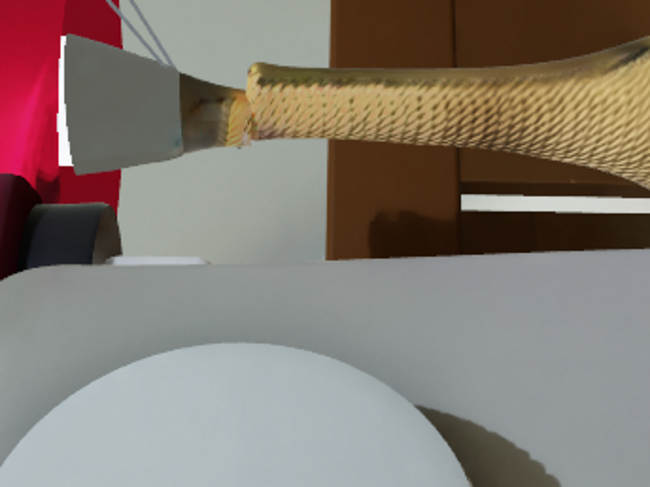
The surface at [463, 268] sits 219 millimetres from the camera.
The surface at [252, 457] sits 166 millimetres from the camera.
In camera coordinates, the surface at [539, 146] has a depth of 605 millimetres.
The actual distance between the surface at [395, 287] and the surface at [252, 457] is close to 57 millimetres.
The range from the camera to the surface at [448, 331] is 210 millimetres.
The camera depth at the surface at [395, 287] is 216 millimetres.
The photo places the surface at [186, 233] at a depth of 1359 millimetres.
